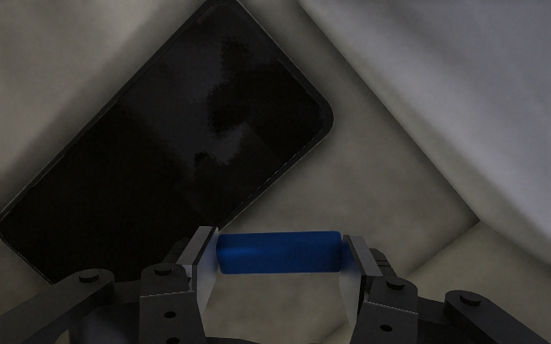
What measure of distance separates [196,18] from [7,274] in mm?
161

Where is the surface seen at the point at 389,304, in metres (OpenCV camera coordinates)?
(0.029, 0.033, 0.100)

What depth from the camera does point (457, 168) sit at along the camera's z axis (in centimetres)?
14.7

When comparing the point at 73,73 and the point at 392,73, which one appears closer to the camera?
the point at 392,73

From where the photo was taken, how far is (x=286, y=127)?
17.2 centimetres

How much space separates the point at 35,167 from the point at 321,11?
150 mm

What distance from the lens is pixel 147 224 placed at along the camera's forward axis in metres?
0.183

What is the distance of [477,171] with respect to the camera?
12.7 cm

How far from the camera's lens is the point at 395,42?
100 mm

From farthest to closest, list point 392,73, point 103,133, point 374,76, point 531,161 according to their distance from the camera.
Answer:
point 103,133
point 374,76
point 392,73
point 531,161

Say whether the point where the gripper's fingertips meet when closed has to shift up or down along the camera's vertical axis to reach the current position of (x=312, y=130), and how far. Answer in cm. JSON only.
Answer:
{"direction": "up", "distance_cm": 5.1}

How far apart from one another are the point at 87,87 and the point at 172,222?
7.3 centimetres

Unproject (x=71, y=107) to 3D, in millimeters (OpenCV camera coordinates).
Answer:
(-95, -30, 183)

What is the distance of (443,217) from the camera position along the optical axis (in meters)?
0.189

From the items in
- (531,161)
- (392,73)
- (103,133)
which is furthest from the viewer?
(103,133)

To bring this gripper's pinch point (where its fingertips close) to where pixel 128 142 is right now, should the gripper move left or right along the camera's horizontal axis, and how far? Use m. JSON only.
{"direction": "left", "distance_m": 0.066}

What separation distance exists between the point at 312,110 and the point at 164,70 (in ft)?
0.216

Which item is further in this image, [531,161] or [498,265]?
[498,265]

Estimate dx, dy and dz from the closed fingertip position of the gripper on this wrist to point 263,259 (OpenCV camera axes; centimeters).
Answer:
(-0.6, 0.0, 0.0)

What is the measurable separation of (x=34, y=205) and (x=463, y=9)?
0.190m

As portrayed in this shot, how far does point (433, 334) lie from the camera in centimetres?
10.2

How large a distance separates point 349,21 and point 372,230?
4.11 inches

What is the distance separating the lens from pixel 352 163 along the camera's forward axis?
0.185 metres

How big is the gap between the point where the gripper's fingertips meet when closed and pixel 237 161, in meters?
0.049

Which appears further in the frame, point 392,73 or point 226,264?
point 226,264

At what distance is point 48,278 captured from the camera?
19.0 centimetres

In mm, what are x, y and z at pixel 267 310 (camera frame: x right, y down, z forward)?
(-4, 71, 202)
